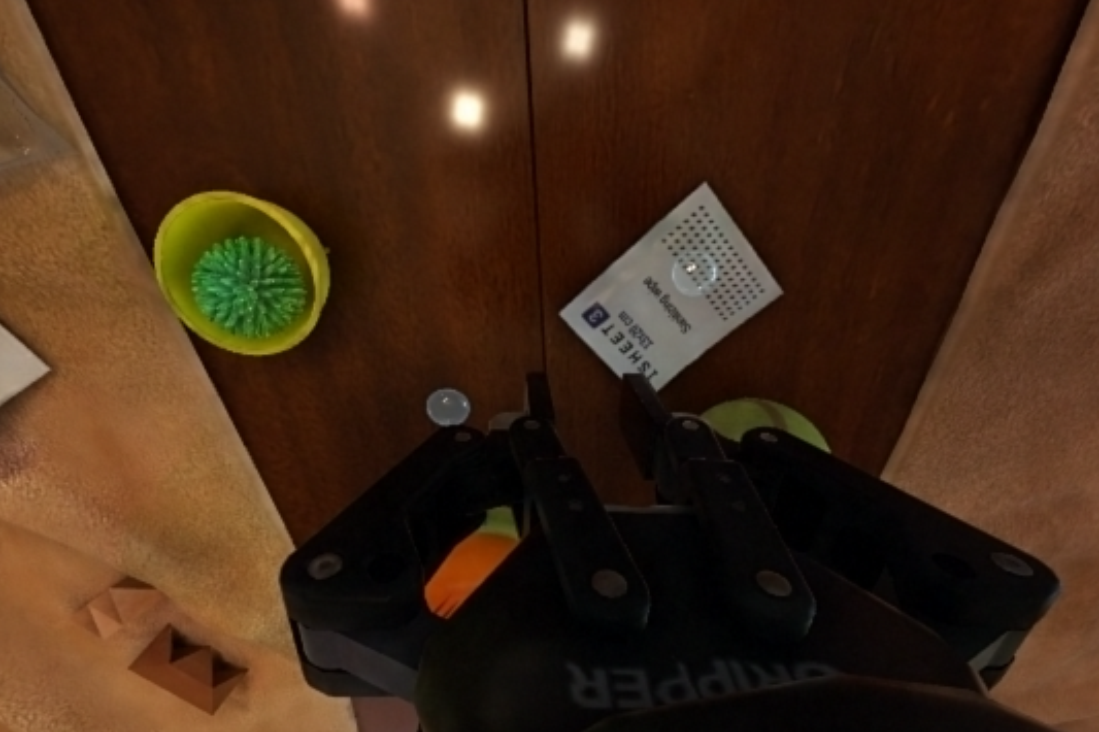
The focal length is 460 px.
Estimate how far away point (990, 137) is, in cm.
18.6
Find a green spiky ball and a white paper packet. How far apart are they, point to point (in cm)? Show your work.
Green spiky ball: at (246, 283), depth ≈ 17.5 cm
White paper packet: at (636, 339), depth ≈ 21.5 cm
Offset across the image ≈ 15.9 cm
Depth offset = 21.5 - 17.5 = 4.0 cm
Distance = √(offset across the image² + depth offset²) = √(15.9² + 4.0²) = 16.4 cm
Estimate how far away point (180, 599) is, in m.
0.26
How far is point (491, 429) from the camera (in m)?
0.13
